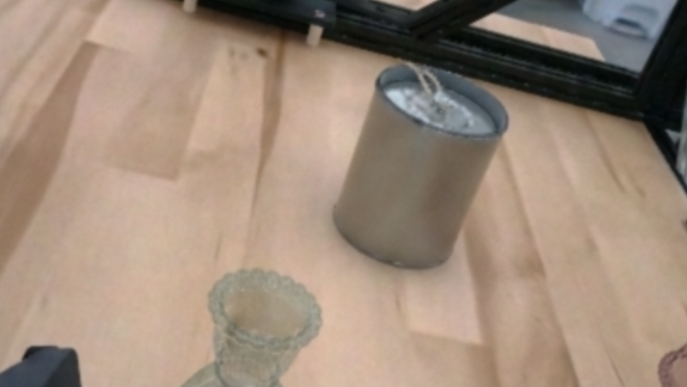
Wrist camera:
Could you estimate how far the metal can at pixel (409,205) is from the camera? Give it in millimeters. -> It's roughly 474 mm from the lens.
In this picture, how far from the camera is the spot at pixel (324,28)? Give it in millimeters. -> Approximately 745 mm.
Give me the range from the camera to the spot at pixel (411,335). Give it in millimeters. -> Roughly 451 mm from the viewpoint.
